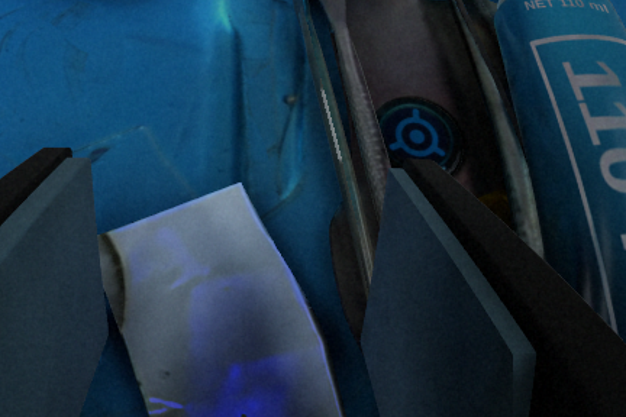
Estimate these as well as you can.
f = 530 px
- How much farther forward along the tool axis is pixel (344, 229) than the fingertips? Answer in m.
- About 0.02m.
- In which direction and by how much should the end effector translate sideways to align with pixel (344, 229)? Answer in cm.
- Right 2cm.
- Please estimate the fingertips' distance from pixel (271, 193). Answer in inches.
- About 1in.
